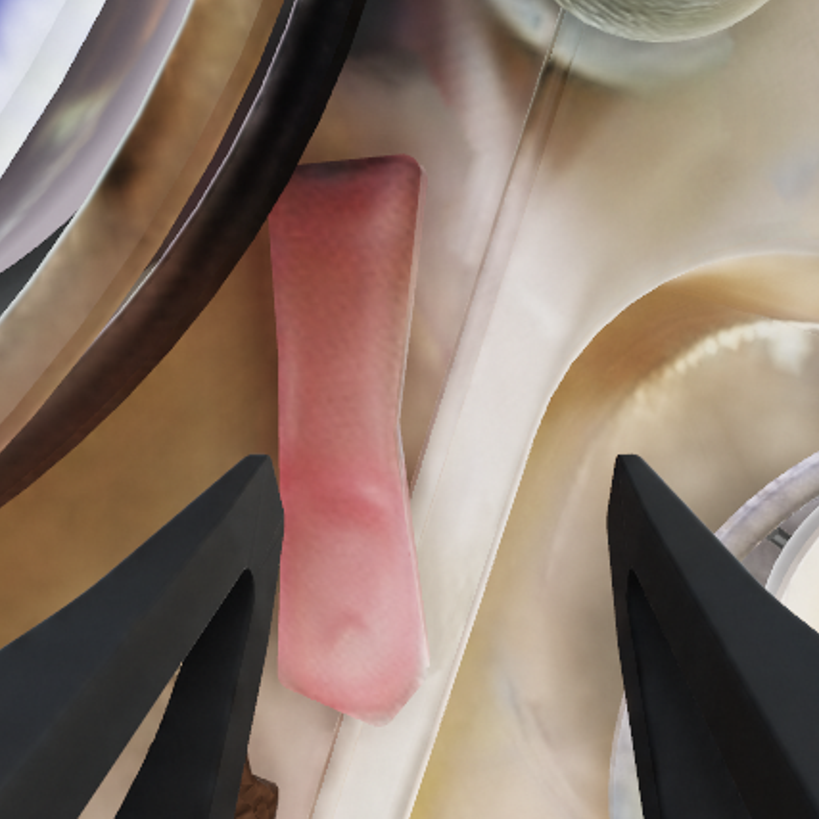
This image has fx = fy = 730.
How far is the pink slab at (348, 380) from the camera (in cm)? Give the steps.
Real size ~ 13.0 cm
Endpoints: (347, 159), (350, 715)
Size in pixels = sqrt((350 - 347)**2 + (715 - 159)**2) = 556 px
Depth = focal length * real size / size in pixels = 730 * 13.0 / 556 = 17.1 cm
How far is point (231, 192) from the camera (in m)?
0.09
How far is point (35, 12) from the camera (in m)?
0.05
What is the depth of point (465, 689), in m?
0.32
